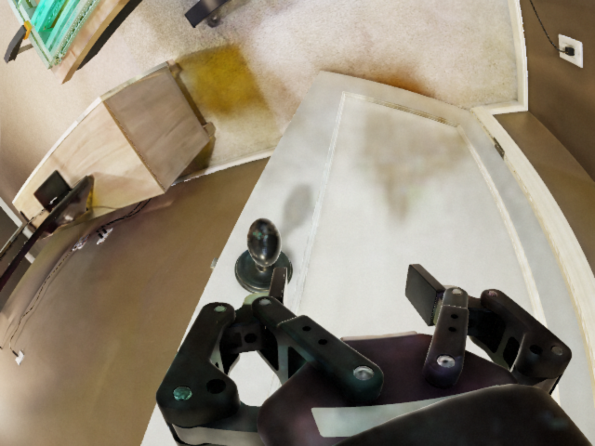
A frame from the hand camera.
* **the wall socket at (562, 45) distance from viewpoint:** 15.8 inches.
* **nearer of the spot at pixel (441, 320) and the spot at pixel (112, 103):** The spot at pixel (441, 320).
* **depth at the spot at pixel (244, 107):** 44.3 inches.
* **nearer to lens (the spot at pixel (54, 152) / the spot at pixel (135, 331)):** The spot at pixel (135, 331).
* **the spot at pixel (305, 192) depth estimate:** 17.2 inches.
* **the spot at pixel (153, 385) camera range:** 21.4 inches.
